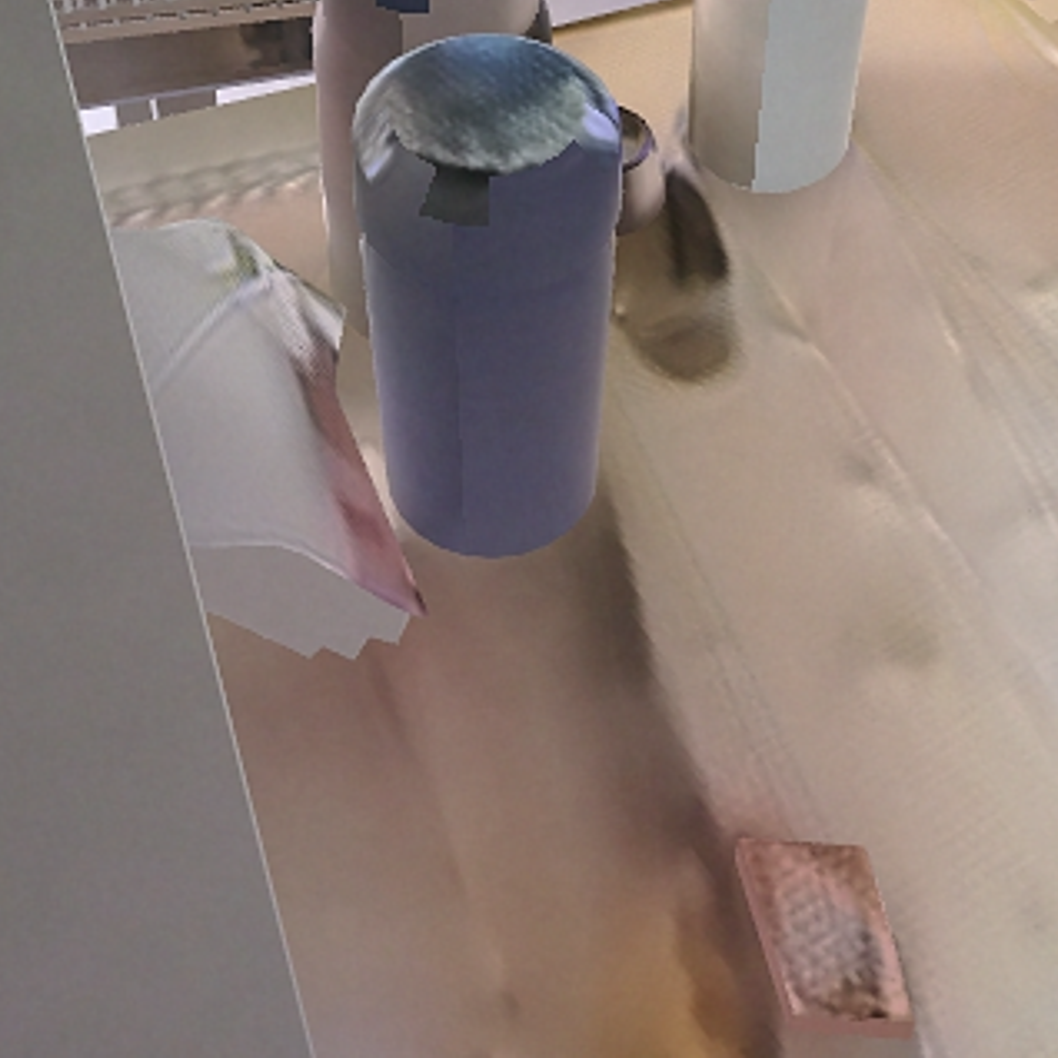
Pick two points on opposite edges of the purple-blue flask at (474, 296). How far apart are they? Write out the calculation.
Real size ≈ 7.9 cm
Edge pixels: (366, 296), (612, 296)
Size in the image = 612 - 366 = 246 px
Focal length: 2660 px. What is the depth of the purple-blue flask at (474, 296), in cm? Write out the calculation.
Distance = focal length * real size / size in the image = 2660 * 7.9 / 246 = 85.4 cm
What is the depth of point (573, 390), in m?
0.875
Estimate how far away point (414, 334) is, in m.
0.843
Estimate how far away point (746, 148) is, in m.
1.030
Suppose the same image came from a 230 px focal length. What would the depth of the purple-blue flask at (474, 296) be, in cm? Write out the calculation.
Distance = focal length * real size / size in the image = 230 * 7.9 / 246 = 7.4 cm
